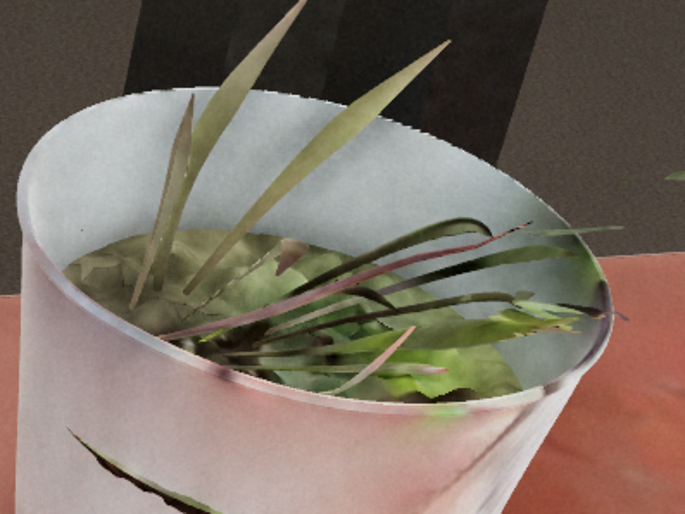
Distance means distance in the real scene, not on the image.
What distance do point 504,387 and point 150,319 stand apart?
7.5 cm

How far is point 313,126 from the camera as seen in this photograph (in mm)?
450

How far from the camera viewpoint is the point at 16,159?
201.9cm

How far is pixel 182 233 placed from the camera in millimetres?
452

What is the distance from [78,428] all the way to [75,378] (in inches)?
0.45

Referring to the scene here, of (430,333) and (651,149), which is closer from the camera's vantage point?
(430,333)

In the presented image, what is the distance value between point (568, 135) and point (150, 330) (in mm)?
1982

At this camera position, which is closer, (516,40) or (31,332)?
(31,332)

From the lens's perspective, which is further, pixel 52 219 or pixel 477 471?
pixel 52 219

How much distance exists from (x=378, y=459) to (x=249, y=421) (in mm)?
24

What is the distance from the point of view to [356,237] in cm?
45.9

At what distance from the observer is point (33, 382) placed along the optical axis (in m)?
0.391

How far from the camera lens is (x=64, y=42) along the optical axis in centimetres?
226.5

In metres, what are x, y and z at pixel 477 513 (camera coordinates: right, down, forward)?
(0.026, 0.049, 0.387)

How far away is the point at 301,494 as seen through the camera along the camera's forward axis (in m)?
0.364

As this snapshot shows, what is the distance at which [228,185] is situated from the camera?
0.453m

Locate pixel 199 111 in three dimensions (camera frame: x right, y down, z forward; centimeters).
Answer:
(-3.1, -3.2, 44.2)
